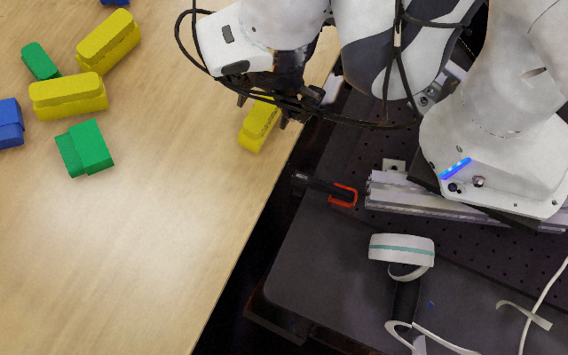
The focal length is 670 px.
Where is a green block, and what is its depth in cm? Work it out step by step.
Location: (92, 158)
Endpoints: (73, 125), (93, 173)
Span in pixels = sqrt((93 - 73)^2 + (173 - 125)^2) = 52 px
True span ≈ 7.0 cm
Distance = focal length * true span / span in pixels = 670 * 7.0 / 52 = 90.2 cm
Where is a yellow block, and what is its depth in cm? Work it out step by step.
Location: (122, 37)
Endpoints: (79, 69), (133, 20)
Span in pixels = sqrt((133 - 79)^2 + (69 - 20)^2) = 73 px
True span ≈ 10.5 cm
Distance = focal length * true span / span in pixels = 670 * 10.5 / 73 = 96.4 cm
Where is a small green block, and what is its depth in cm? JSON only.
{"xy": [37, 56], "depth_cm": 92.1}
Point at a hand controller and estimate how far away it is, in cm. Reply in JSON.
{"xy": [404, 250], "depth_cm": 87.6}
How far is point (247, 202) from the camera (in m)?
0.918
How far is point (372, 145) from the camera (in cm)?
100.6
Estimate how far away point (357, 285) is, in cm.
95.0
